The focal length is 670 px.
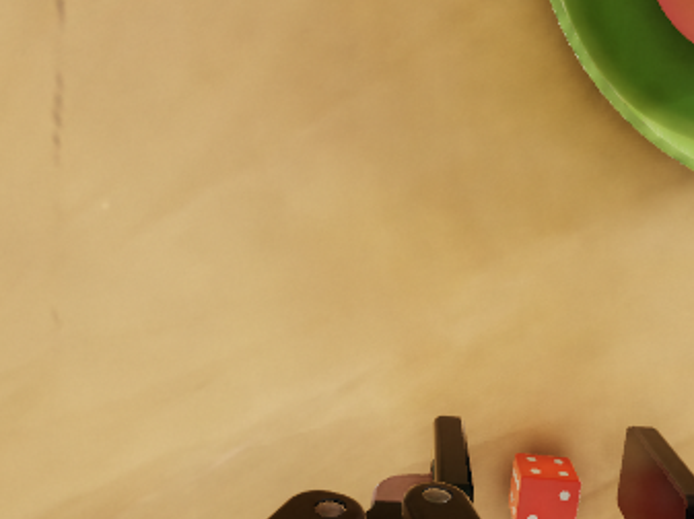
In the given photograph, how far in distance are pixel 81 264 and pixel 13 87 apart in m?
0.045

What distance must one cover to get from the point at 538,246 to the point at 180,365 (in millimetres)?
100

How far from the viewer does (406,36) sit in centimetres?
16.5

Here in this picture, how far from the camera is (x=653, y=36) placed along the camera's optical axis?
156mm

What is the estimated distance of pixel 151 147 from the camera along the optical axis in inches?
6.97

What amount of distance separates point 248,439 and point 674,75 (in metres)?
0.143

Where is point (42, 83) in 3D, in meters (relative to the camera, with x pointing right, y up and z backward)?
(-0.073, 0.042, -0.178)

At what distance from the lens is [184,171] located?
177 millimetres

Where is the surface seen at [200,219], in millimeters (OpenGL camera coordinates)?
(-36, 9, -178)

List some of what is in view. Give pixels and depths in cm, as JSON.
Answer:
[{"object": "red die", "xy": [538, 480], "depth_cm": 15.9}]

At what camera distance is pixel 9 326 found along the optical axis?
18.8 cm

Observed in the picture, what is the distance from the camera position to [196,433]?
0.610ft

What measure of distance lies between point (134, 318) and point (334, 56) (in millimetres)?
85

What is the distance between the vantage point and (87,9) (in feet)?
0.572

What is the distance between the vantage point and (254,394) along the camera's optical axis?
0.598 feet
